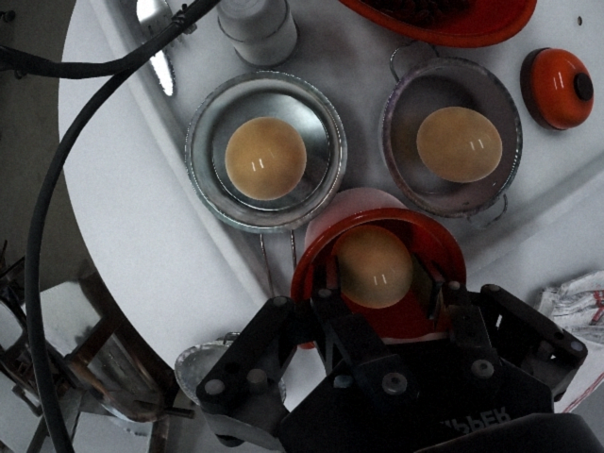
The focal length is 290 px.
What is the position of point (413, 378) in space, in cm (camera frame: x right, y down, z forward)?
(2.9, 3.9, 6.5)

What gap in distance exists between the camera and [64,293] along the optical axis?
2.115 feet

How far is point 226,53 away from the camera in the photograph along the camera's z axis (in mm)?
176

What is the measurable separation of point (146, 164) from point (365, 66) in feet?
0.59

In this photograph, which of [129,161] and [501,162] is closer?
[501,162]

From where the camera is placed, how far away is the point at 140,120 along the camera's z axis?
19.7 cm

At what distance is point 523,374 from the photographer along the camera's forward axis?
0.07 meters

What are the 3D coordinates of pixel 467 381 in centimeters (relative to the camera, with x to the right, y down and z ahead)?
(4.3, 4.0, 6.1)

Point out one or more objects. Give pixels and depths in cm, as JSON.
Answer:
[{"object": "orange dome", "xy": [566, 86], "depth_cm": 13.1}, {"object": "egg", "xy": [377, 276], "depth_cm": 13.6}]

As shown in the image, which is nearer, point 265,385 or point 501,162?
point 265,385

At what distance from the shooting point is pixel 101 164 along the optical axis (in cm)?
20.9

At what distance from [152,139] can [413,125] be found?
0.19m

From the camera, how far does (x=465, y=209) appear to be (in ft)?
0.54

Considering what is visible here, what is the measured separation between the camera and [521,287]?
0.23 m

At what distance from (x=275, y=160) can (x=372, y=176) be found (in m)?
0.09

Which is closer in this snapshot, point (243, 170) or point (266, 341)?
point (266, 341)

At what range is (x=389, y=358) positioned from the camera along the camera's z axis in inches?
2.84

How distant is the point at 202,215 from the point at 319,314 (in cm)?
11.5
